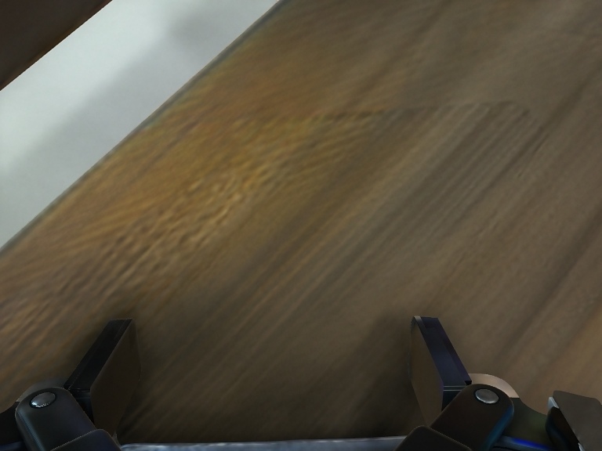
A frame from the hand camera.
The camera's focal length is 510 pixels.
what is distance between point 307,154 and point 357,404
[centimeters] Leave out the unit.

9.0

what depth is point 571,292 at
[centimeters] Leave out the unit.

17.8

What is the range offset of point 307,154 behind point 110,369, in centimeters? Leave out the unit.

5.5

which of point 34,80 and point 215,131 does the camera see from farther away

point 34,80

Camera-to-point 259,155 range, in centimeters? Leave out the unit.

19.3

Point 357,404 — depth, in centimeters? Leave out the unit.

16.8

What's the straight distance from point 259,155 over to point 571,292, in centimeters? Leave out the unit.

12.1

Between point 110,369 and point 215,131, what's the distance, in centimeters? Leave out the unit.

9.6

